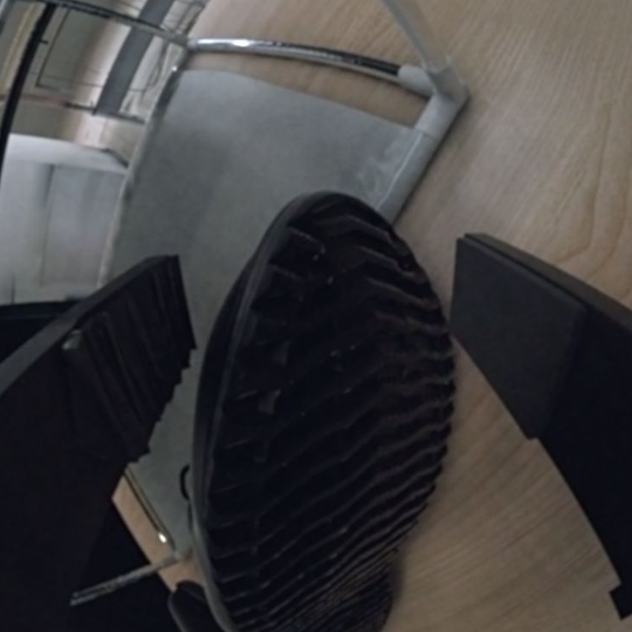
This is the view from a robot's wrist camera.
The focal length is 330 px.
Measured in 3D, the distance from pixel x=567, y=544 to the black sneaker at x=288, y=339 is 156 millimeters.
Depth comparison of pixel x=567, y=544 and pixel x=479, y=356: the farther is pixel x=567, y=544.
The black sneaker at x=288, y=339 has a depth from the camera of 68 millimeters.
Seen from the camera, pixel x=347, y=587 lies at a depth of 99 millimeters.
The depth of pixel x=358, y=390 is 84 millimeters.
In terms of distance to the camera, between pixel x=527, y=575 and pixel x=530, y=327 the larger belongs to pixel x=527, y=575.
